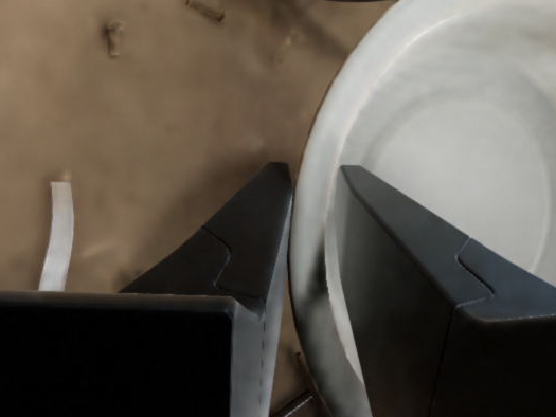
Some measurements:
For the fingers to point straight at the white strip, how much horizontal and vertical travel is needed? Left: 7.2 centimeters, down: 5.0 centimeters
How far must I push the gripper forward so the fingertips line up with the white strip? Around 5.4 centimeters
